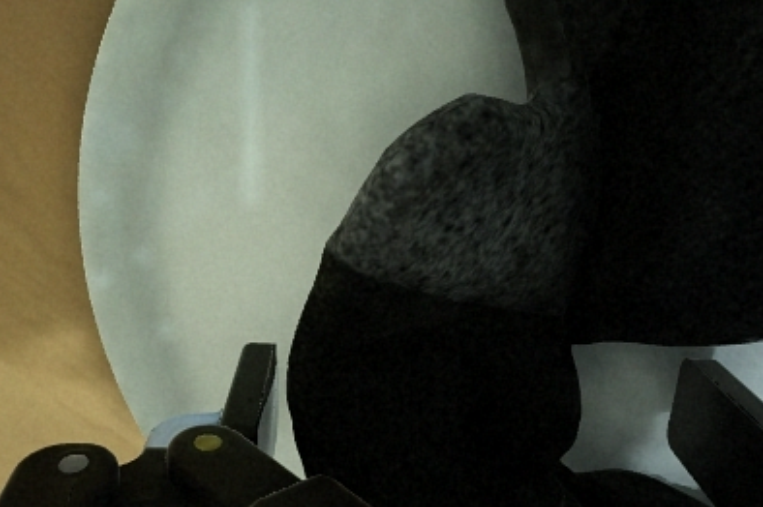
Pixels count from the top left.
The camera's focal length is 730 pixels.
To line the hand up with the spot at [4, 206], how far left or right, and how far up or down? left 133 mm, up 22 mm
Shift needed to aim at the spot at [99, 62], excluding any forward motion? left 83 mm, up 66 mm
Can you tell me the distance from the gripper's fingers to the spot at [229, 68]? 87 mm
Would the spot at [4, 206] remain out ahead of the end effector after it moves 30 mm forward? yes
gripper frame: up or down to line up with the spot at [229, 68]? up
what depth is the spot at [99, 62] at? 162 mm
